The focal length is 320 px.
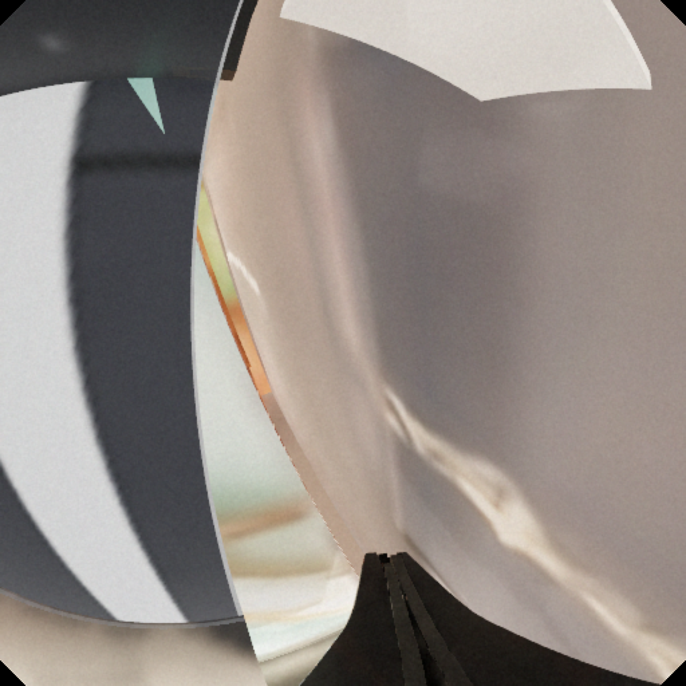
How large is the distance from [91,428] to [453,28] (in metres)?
0.074

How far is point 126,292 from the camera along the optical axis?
0.040 metres

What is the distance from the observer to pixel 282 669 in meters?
0.116

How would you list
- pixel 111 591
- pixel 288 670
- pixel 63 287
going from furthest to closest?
pixel 288 670
pixel 111 591
pixel 63 287

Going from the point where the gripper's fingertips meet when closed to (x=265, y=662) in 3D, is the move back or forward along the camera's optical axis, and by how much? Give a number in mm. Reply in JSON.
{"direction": "forward", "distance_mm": 49}

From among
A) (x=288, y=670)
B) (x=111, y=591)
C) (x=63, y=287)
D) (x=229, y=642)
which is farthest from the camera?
(x=288, y=670)

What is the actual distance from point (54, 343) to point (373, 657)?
0.066m

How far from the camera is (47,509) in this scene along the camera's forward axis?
0.141 ft

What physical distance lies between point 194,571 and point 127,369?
66mm

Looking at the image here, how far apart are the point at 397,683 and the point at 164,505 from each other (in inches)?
2.26

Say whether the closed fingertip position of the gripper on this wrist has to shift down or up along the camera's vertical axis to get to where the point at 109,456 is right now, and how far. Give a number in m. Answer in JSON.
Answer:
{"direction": "up", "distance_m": 0.038}

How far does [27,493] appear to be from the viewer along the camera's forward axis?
1.57 inches

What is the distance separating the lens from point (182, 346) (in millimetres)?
48

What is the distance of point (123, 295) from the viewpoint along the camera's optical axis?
1.59 inches

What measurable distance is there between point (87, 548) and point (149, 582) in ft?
0.076

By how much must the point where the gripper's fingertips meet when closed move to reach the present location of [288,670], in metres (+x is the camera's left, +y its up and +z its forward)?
(0.043, -0.130, 0.044)

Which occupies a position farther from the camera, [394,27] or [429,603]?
[429,603]

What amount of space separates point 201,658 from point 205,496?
5.5 cm

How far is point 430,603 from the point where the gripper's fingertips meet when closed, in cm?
3.2

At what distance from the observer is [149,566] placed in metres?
0.061

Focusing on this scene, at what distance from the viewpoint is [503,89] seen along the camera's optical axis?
0.025 meters

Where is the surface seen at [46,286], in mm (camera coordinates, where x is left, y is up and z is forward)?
(45, 9, 33)

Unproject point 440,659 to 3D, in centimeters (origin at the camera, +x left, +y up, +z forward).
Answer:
(-1.3, -4.1, 2.6)

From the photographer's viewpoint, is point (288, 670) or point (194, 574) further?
point (288, 670)

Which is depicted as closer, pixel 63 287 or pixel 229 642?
pixel 229 642

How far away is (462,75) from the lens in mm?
25

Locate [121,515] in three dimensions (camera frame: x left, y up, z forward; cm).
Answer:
(4.9, -3.8, 5.2)
